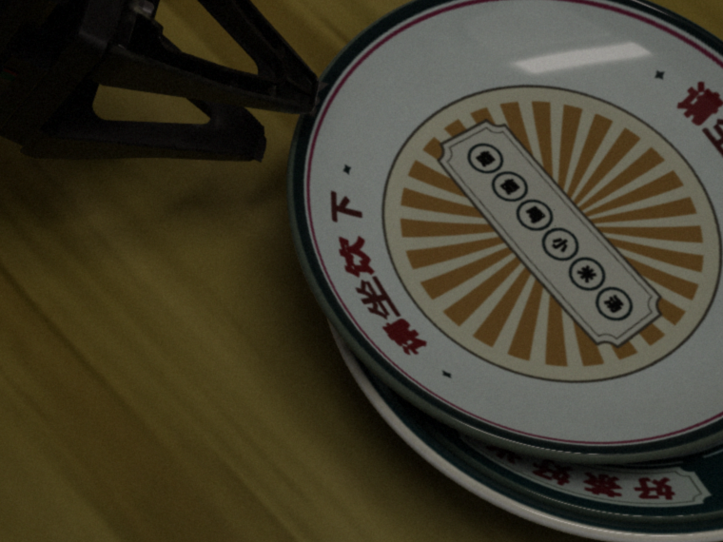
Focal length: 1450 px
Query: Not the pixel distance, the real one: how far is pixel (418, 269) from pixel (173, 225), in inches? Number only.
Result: 4
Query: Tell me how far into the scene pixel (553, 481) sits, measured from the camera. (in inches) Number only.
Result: 18
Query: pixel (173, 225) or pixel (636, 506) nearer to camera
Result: pixel (636, 506)
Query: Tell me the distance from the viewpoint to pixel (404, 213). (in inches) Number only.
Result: 19
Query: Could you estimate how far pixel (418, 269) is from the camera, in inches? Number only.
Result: 19
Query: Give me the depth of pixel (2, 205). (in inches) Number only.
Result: 21
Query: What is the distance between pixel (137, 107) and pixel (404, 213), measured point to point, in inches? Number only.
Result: 5
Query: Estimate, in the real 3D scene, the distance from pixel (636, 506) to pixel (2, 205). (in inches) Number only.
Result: 10
